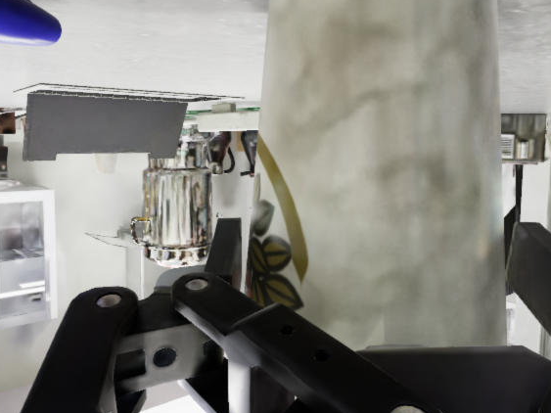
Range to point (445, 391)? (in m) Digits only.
0.090
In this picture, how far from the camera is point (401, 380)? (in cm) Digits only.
9.2
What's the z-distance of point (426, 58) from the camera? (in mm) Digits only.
119
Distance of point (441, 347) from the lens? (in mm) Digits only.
101
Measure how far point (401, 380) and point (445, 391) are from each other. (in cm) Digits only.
0.8
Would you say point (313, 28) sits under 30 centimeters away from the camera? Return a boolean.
true
